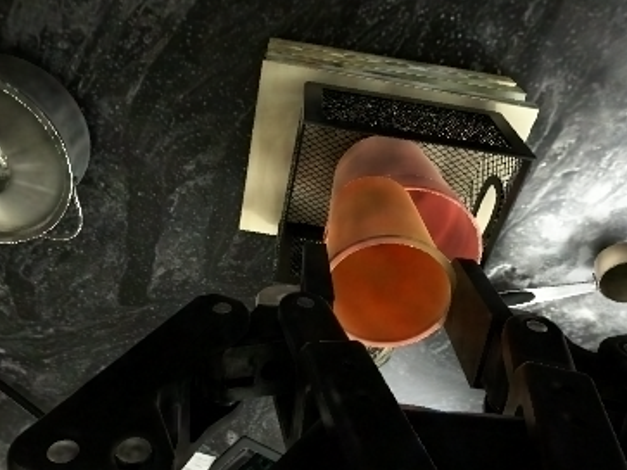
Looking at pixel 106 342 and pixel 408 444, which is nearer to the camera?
pixel 408 444

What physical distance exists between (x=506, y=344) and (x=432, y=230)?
0.645ft

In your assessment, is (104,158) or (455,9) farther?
(104,158)

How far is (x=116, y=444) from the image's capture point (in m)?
0.078

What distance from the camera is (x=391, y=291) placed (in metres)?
0.195

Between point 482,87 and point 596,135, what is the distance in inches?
4.26

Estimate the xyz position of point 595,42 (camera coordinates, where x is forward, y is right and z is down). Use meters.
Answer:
(0.352, 0.172, -0.119)

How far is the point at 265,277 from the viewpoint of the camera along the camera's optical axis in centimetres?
45.0

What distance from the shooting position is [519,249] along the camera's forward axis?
435mm

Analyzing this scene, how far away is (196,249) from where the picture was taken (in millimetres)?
435

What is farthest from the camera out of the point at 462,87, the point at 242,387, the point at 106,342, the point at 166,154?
the point at 106,342

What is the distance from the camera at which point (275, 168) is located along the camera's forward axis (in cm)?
33.2

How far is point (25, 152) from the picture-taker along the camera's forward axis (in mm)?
326

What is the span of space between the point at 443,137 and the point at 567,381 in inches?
7.09

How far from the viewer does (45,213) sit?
355mm

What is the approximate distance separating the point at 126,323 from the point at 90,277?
0.186ft

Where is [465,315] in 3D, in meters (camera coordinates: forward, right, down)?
(0.153, 0.041, 0.022)
